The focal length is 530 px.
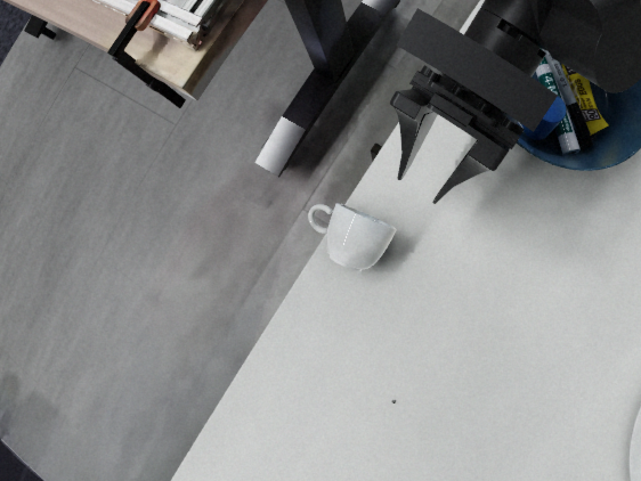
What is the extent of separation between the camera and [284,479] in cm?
50.5

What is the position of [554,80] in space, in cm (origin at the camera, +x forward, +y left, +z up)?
(47.4, -22.7, 16.1)

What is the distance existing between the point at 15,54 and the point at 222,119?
2.896 ft

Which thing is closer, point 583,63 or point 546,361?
point 583,63

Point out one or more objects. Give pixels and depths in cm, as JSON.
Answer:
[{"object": "small cup", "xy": [357, 236], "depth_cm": 45.9}]

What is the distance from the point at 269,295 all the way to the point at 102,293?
1.686 feet

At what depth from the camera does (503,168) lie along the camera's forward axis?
1.633 feet

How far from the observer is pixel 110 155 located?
1.502 meters

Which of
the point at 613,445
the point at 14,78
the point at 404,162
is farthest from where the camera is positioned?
the point at 14,78

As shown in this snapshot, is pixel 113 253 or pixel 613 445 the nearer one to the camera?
pixel 613 445

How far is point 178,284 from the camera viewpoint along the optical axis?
1.434 meters

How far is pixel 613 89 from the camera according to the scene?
284 mm

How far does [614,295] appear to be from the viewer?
1.542 feet

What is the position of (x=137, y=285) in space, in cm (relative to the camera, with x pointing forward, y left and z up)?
(145.4, 52.1, -12.1)

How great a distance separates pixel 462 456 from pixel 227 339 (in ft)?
3.284

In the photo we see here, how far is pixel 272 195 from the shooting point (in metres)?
1.413

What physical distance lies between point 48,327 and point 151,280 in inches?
15.75

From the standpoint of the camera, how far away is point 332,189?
1389 mm
